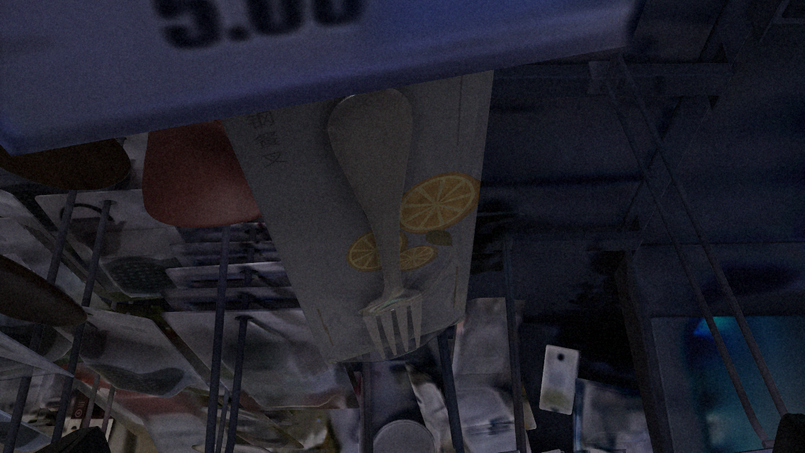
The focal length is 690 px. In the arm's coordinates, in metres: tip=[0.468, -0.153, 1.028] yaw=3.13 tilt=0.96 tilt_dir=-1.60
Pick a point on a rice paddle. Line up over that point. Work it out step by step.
Rice paddle: at (47, 299)
Spot straight below the gripper: below the picture
Offset right in the picture ≈ -0.181 m
Offset up in the picture ≈ 0.111 m
Picture right, in the arm's axes = (cos(yaw), sin(yaw)) = (cos(3.13), sin(3.13)) = (-1.000, 0.012)
Picture up, in the arm's axes = (-sin(yaw), cos(yaw)) = (-0.012, -1.000)
Move = offset right * picture right + offset up * picture up = -0.181 * (-1.000, 0.012) + 0.111 * (-0.012, -1.000) = (0.180, -0.113) m
Goal = tip + move = (0.468, -0.153) + (0.180, -0.113) = (0.648, -0.266) m
Distance to move = sqrt(0.180^2 + (-0.113)^2) = 0.213 m
Lined up to begin with (within 0.02 m)? 0.213 >= 0.02, so no
